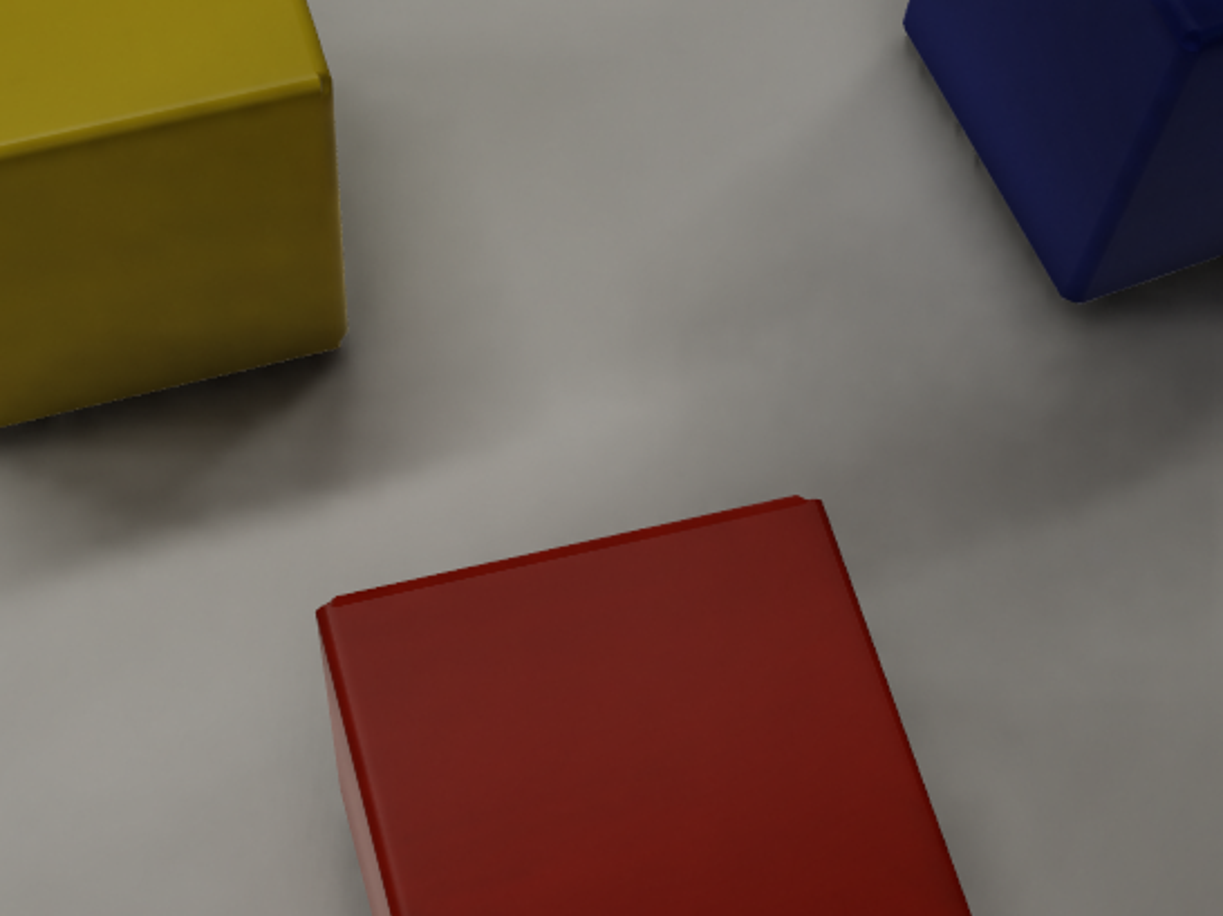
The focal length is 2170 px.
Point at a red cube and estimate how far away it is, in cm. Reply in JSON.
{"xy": [661, 903], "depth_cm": 19.0}
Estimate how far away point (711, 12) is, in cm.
29.3
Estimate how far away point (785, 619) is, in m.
0.201
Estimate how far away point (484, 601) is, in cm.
20.1
